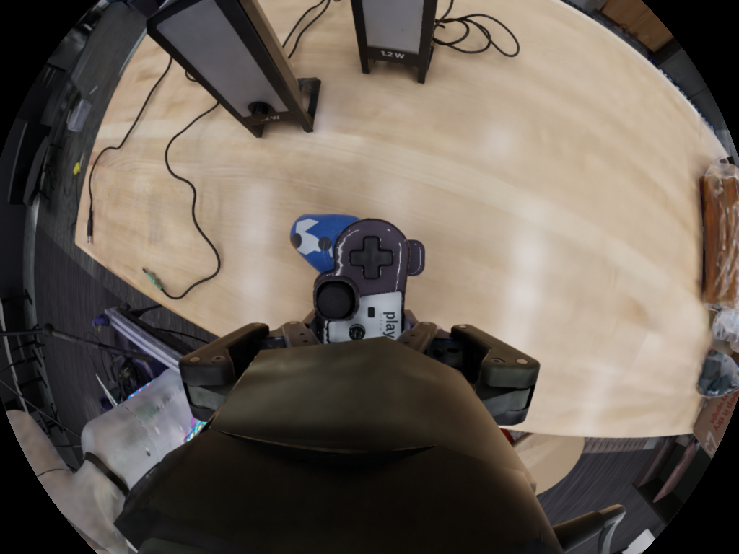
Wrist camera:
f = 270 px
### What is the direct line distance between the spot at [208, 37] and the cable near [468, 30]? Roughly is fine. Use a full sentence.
The spot at [208, 37] and the cable near [468, 30] are 21 centimeters apart.

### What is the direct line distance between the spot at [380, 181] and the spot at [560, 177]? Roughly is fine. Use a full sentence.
The spot at [380, 181] and the spot at [560, 177] are 18 centimeters apart.

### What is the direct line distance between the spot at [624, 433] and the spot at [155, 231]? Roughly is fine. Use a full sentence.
The spot at [624, 433] and the spot at [155, 231] are 71 centimeters apart.

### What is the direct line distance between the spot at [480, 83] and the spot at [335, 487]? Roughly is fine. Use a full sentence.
The spot at [480, 83] and the spot at [335, 487] are 30 centimeters apart.

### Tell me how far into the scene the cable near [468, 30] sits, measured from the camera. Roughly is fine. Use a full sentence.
From where the picture was taken, the cable near [468, 30] is about 16 centimeters away.

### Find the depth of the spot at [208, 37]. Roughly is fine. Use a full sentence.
The distance between the lens and the spot at [208, 37] is 9 centimeters.

